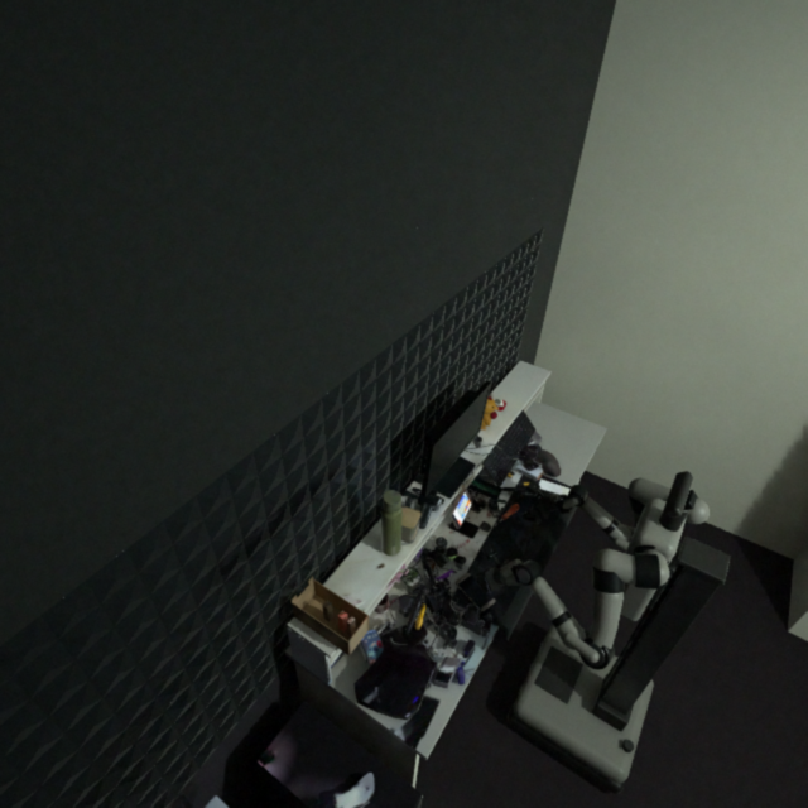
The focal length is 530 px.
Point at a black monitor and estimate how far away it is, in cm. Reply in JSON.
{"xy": [448, 441], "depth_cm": 191.5}
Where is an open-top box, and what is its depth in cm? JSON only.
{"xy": [308, 597], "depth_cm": 169.1}
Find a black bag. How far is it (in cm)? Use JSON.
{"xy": [413, 673], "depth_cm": 169.4}
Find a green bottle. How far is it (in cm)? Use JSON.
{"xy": [393, 544], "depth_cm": 180.5}
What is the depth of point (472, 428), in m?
2.129
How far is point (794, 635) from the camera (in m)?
2.678
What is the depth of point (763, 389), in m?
2.654
